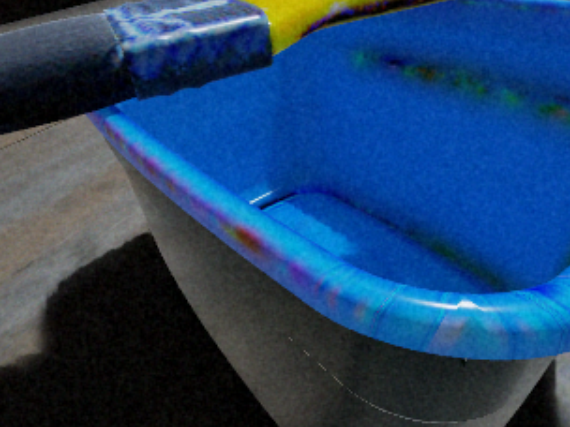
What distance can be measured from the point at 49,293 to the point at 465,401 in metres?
0.164

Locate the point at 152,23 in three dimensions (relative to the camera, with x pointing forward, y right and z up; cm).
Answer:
(6.8, -2.5, 3.6)

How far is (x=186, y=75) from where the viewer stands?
68mm

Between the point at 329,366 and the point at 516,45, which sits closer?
the point at 329,366

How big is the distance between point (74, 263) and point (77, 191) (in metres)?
0.060

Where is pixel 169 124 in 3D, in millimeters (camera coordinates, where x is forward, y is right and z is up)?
(148, -46, 37)

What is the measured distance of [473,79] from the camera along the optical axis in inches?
4.73

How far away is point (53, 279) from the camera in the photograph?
16.5cm

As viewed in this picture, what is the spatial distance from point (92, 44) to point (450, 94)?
0.109 m

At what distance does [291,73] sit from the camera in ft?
0.565

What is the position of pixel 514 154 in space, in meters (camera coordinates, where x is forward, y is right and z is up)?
(0.120, 0.068, 0.019)

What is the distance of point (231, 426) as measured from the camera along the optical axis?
4.65 inches

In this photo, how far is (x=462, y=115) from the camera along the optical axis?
0.420 feet

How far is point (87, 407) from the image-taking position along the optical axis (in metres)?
0.124

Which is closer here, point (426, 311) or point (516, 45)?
point (426, 311)

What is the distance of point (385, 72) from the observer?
5.62 inches

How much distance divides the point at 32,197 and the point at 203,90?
132 mm

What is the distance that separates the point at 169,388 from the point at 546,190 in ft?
0.419

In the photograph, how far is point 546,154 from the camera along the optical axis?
0.113 meters

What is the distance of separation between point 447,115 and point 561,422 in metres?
0.091
